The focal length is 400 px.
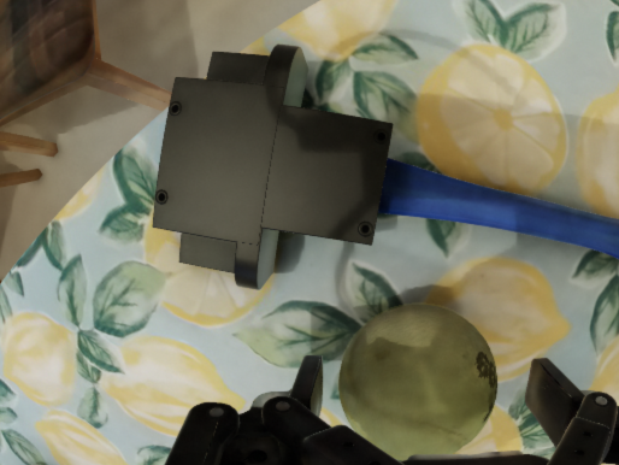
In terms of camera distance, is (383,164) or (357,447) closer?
(357,447)

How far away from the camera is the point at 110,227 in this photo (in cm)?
20.8

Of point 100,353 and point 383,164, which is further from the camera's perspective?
point 100,353

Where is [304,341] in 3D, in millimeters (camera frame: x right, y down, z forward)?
(-3, 54, 198)

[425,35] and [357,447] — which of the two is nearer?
[357,447]

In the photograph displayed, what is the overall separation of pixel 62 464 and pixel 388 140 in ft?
1.049

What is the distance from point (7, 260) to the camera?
1117 millimetres

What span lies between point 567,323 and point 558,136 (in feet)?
0.318

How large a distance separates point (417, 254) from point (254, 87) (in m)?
0.105

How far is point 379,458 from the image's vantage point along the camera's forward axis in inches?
3.04

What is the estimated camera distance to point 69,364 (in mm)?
222

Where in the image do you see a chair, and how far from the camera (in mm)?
(3,68), 549 mm

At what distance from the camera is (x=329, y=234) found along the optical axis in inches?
5.75

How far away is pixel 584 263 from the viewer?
172 mm

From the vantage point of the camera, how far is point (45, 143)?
38.42 inches

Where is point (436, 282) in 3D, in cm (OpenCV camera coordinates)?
(6.1, 2.4, 18.5)

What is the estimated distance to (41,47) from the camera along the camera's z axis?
1.742 feet

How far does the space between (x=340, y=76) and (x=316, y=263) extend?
0.090 metres
